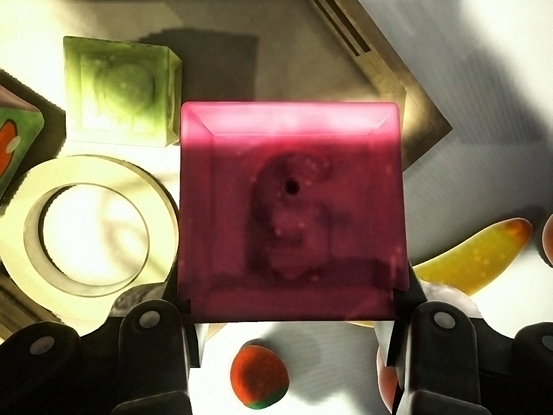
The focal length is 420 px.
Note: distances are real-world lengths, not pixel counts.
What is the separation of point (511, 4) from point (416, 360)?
0.999 ft

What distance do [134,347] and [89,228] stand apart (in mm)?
239

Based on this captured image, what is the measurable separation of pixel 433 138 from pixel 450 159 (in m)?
0.070

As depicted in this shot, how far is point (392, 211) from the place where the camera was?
3.84 inches

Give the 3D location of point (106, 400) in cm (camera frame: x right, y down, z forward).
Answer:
(-3.3, 3.8, 8.2)

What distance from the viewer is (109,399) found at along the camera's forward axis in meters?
0.082

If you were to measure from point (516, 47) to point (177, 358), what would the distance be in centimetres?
32.1

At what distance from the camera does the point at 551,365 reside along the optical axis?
0.073 m

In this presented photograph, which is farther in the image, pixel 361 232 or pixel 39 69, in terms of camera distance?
pixel 39 69

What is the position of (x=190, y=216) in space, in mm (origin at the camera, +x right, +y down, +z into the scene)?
(-20, 2, 96)

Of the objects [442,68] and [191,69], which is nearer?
[191,69]

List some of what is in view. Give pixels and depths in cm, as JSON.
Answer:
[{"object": "pale yellow block", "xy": [138, 81], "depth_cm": 22.4}, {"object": "pink block", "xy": [314, 233], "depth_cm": 9.7}, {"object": "small red fruit", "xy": [264, 385], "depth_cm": 29.3}]

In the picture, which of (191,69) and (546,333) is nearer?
(546,333)

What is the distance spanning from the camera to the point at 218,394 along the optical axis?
0.338 metres

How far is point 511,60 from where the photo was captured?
297 mm

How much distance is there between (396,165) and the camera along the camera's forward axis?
99mm

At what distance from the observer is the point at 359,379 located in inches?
13.64

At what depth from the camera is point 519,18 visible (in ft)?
0.953
